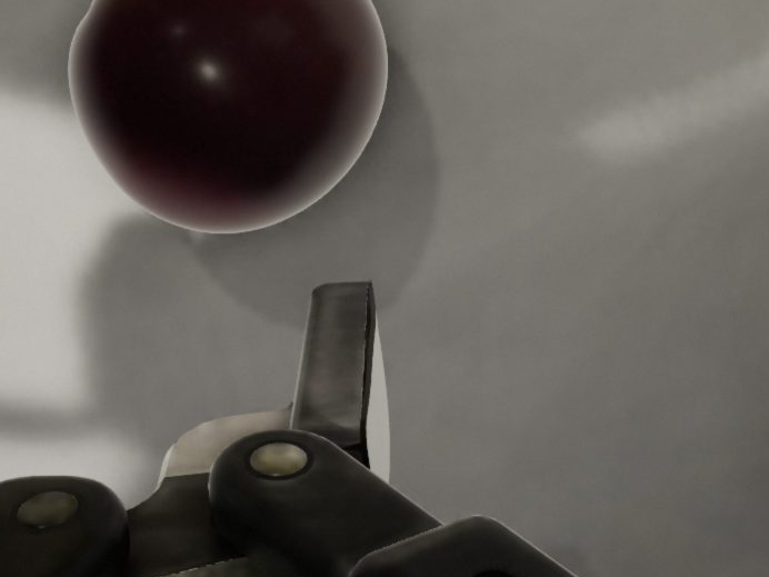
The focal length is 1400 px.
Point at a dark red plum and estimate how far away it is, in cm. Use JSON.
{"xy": [173, 108], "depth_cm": 20.8}
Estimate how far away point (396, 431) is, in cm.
27.9
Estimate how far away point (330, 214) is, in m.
0.27
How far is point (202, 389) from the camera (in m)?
0.28
